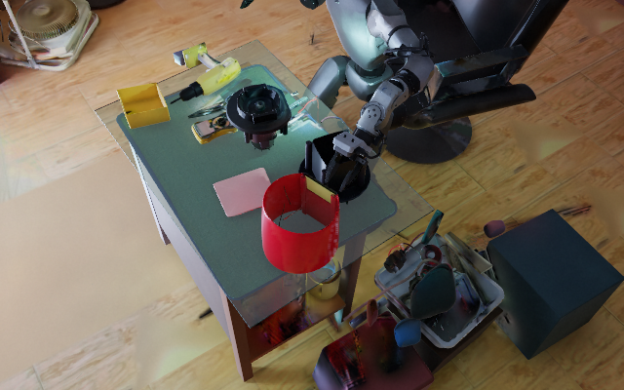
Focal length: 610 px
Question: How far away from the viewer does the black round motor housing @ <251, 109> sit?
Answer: 1.63 m

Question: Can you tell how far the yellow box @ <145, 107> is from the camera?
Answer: 1.81 m

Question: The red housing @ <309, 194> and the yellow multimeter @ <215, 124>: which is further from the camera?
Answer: The yellow multimeter

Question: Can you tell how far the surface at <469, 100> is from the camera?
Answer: 2.17 m

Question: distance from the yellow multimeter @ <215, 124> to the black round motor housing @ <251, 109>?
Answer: 0.17 m

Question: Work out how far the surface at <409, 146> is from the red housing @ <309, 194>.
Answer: 1.21 m

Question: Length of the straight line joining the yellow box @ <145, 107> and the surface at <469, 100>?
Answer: 1.12 m

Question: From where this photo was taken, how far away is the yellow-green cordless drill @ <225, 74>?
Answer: 1.85 m

